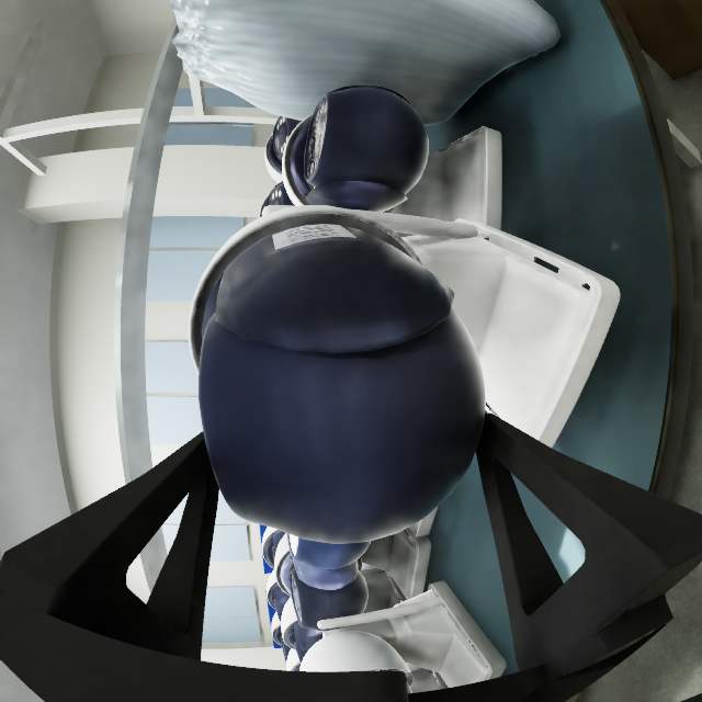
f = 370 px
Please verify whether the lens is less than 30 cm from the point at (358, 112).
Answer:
Yes.
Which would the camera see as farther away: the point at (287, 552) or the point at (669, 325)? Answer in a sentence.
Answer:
The farther one is the point at (287, 552).
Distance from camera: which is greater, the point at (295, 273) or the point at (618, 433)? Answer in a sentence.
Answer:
The point at (618, 433) lies farther out.
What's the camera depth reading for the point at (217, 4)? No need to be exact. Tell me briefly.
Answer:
About 16 cm.
